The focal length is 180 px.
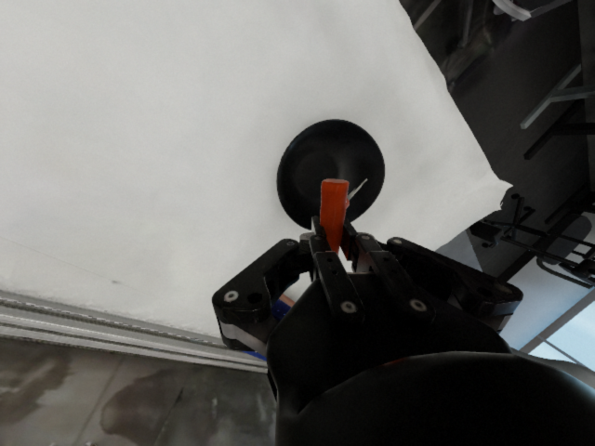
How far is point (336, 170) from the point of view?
1.126ft

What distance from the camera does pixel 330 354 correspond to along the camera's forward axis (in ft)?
0.185

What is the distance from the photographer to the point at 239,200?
0.322m

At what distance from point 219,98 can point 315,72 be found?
14.8 cm

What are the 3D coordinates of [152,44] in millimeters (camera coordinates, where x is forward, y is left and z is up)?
(219, 175, 215)

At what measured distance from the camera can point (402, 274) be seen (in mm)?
80

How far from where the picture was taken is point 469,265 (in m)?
0.769

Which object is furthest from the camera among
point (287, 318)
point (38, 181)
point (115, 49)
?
point (38, 181)

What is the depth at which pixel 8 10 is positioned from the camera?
183 mm

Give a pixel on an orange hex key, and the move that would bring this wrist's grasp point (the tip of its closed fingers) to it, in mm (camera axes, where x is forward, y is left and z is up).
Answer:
(332,193), offset (-37, 3, 24)

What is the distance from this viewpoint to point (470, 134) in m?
0.365

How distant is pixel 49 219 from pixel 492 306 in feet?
1.554

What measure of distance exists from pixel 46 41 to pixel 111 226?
0.221 meters

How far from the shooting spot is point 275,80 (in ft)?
0.871

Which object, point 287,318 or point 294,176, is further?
point 294,176

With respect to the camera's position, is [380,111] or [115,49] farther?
[380,111]

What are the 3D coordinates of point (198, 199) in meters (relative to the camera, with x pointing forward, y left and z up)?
(0.303, 0.165, 0.039)

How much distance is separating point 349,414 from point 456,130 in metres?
0.480
